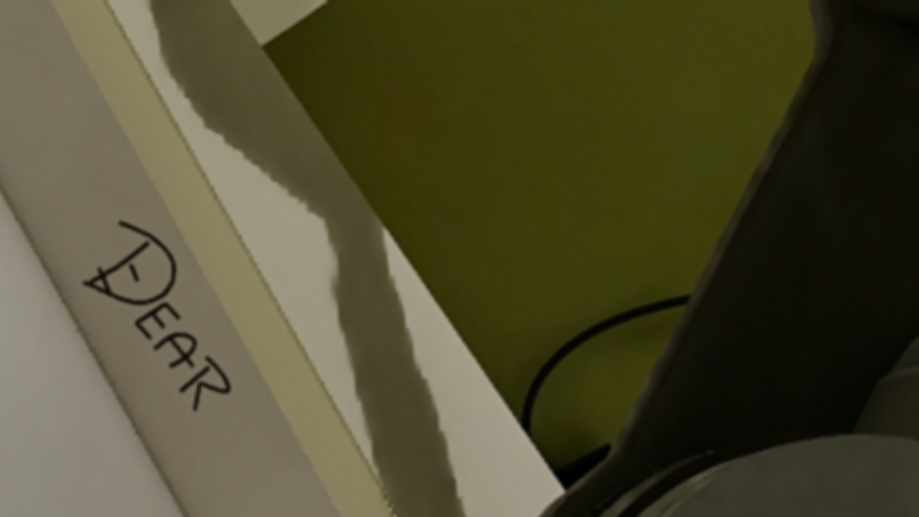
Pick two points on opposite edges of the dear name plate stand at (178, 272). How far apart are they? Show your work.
Actual size ~ 5.6 cm
Edges: (77, 330), (241, 237)
Size in pixels = sqrt((241 - 77)**2 + (330 - 237)**2) = 189 px
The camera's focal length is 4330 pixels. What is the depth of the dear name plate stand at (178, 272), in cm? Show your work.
Depth = focal length * actual size / size in pixels = 4330 * 5.6 / 189 = 128.3 cm
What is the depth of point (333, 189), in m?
1.578
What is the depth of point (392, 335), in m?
1.548
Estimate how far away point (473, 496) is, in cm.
153.4
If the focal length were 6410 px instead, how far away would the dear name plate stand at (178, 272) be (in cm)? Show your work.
Depth = focal length * actual size / size in pixels = 6410 * 5.6 / 189 = 189.9 cm
